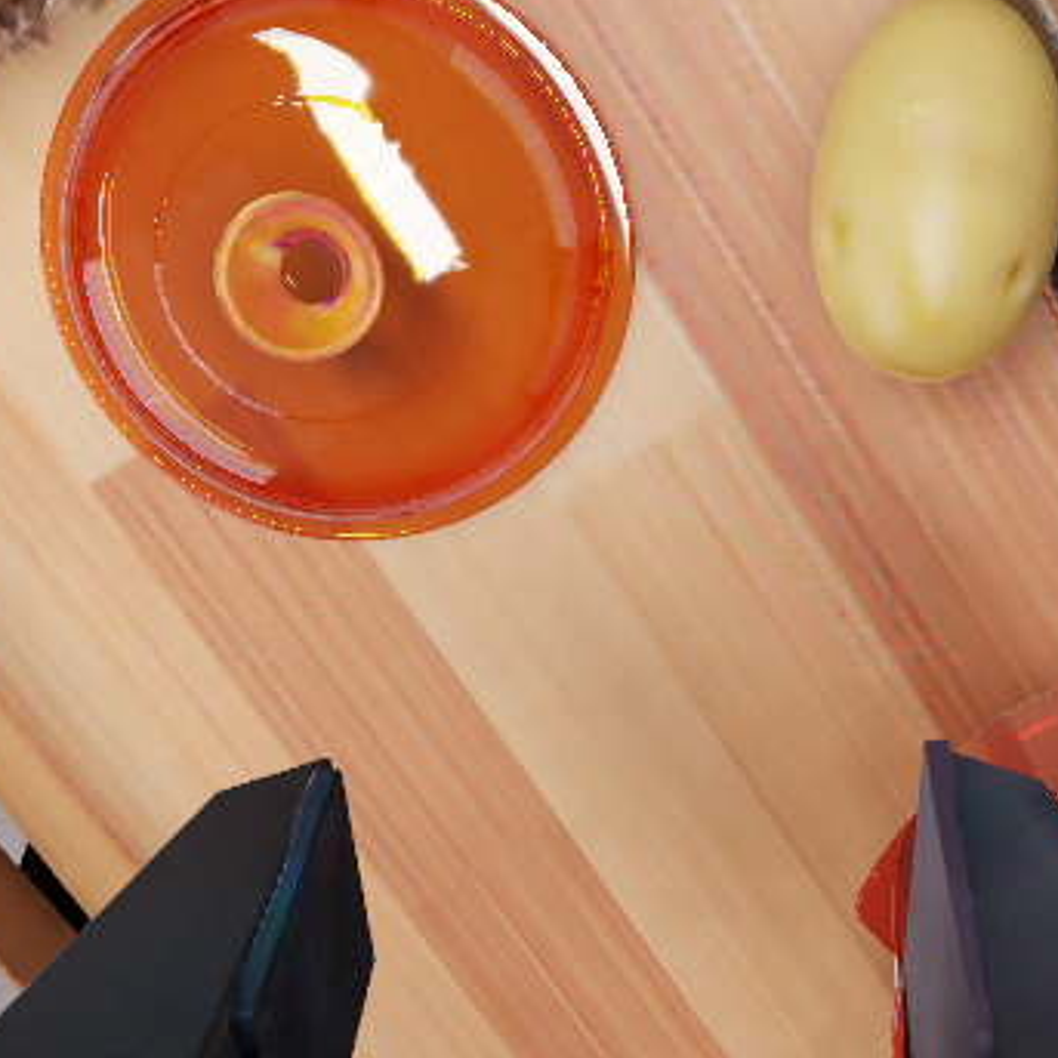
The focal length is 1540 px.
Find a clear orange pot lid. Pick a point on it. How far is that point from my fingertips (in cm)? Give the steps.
Where the fingertips would meet: pixel (633, 872), depth: about 12.7 cm
Clear orange pot lid: pixel (399, 319), depth: about 21.1 cm
Ahead = object depth - fingertip depth = 21.1 - 12.7 = 8.4 cm
Right of the fingertips: about -3.5 cm
Down from the fingertips: about -5.4 cm
Distance = sqrt(ahead^2 + right^2 + down^2) = sqrt(8.4^2 + (-3.5)^2 + (-5.4)^2) = 10.6 cm
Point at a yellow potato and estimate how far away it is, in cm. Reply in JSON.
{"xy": [970, 158], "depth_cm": 18.8}
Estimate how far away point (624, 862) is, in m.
0.248
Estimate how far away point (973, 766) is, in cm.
12.3
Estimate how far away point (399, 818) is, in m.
0.247
